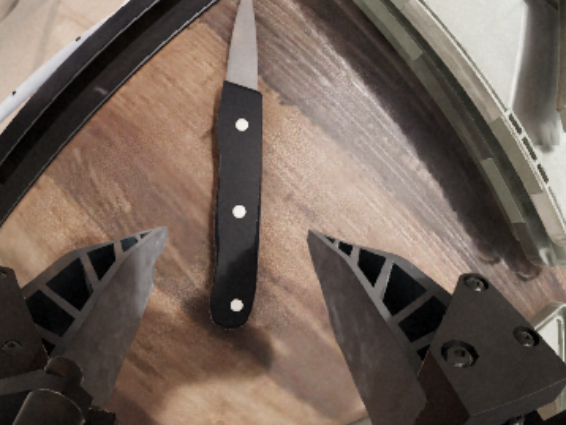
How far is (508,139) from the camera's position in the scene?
0.137 meters

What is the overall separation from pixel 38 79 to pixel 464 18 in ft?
2.302

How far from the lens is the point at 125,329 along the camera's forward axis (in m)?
0.075

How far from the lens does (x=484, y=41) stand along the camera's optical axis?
14.3 centimetres

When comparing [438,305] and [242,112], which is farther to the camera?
[242,112]

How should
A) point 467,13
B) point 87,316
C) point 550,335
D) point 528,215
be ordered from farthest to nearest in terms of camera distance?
point 550,335
point 528,215
point 467,13
point 87,316

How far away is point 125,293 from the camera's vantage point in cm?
7.6

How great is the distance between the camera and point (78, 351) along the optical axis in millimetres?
51

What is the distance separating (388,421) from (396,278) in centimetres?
3.7

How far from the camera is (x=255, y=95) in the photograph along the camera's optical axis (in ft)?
0.526

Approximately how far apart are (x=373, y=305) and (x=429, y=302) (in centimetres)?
1.4

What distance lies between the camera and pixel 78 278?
2.93 inches

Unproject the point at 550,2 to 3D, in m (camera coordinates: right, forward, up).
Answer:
(0.182, 0.151, 0.131)

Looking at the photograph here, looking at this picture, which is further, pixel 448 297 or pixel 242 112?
pixel 242 112

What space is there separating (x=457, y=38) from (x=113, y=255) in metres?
0.167

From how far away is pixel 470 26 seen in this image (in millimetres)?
142

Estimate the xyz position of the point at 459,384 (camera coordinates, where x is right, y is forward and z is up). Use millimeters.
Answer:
(24, 40, -24)
